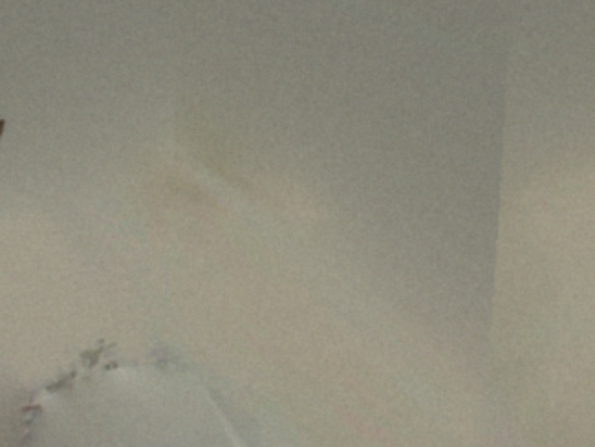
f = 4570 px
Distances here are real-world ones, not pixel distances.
dist pixel <178, 425> to pixel <86, 424>?

0.08 meters

Pixel <129, 396> is how far from the camera?

4.20 meters

Find the real distance, not the image one, between pixel <129, 396> and pixel <226, 442>.

0.10 meters

Pixel <178, 425> — depth?

4.18 meters

Pixel <226, 442> — depth?

4.18 meters

is the camera less than 8 meters away from pixel <107, 416>
Write 1 for yes and 0 for no.

1

From this vantage point, how far off is pixel <158, 392>?

4.21 meters

